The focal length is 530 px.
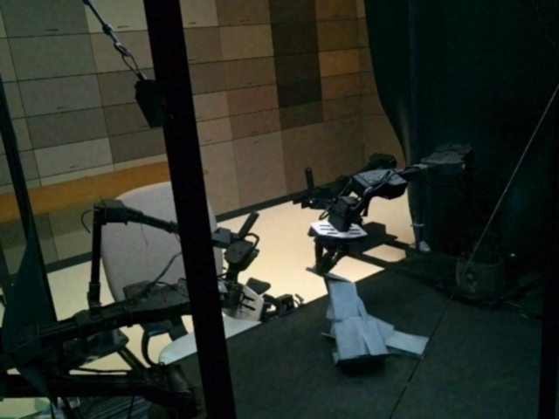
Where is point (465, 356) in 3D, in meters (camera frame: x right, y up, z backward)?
(0.427, -0.337, -1.206)

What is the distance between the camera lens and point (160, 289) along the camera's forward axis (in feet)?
2.955

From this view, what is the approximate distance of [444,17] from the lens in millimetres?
1546

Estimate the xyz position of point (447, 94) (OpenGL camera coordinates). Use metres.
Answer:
(0.509, 0.348, -1.594)

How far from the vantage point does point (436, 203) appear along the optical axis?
68.29 inches

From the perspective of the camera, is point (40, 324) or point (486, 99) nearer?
point (40, 324)

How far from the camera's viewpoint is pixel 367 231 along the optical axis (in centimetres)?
187.6

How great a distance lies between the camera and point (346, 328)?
3.835 ft

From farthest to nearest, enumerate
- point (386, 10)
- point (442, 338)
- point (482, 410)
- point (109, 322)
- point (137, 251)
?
1. point (137, 251)
2. point (386, 10)
3. point (442, 338)
4. point (482, 410)
5. point (109, 322)

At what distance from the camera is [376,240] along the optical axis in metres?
1.916

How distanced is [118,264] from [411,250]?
1.025 meters

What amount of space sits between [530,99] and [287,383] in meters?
0.981

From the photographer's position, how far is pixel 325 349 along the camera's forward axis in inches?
50.89

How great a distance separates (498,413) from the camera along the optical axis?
1.014m

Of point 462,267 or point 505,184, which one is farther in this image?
point 505,184

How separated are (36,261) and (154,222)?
0.481 metres

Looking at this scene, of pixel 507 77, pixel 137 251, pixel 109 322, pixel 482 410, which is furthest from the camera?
pixel 137 251

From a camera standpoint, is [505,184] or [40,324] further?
[505,184]

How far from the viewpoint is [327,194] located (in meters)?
1.770

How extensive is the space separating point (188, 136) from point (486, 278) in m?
1.228

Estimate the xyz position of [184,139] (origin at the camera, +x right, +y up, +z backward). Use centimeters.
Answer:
(-7.3, 5.4, -40.7)

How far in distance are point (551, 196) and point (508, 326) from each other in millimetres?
635

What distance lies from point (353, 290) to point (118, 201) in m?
0.636
